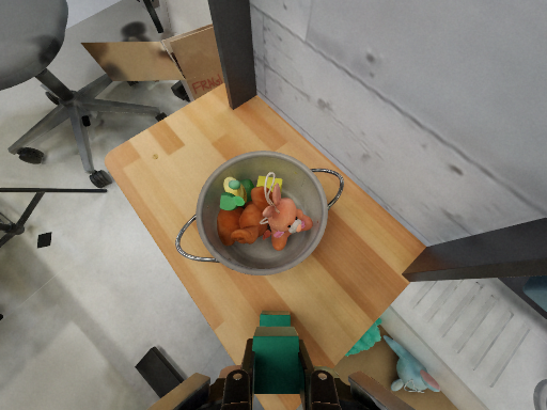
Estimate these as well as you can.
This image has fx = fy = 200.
shallower of the chair @ (x=42, y=32) and the green block @ (x=275, y=369): the green block
the light blue plush toy @ (x=410, y=373) z-depth: 26.4cm
depth at pixel (x=345, y=57): 17.6cm
the coral plush rabbit @ (x=281, y=215) depth: 19.7cm
